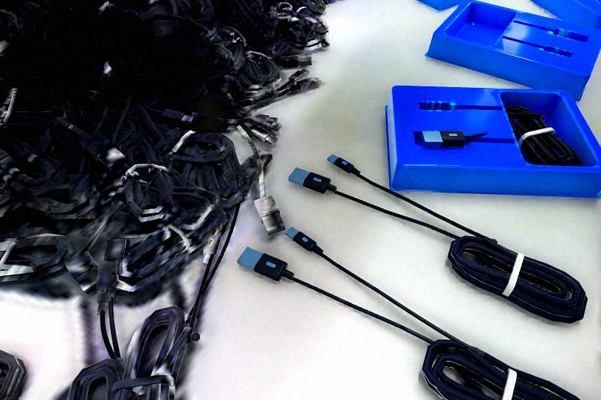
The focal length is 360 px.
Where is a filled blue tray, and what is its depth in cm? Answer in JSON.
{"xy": [475, 113], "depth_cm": 27.1}
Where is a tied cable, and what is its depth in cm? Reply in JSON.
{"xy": [509, 381], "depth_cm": 16.7}
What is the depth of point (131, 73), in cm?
29.0
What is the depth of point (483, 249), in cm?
21.3
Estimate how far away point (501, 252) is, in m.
0.21
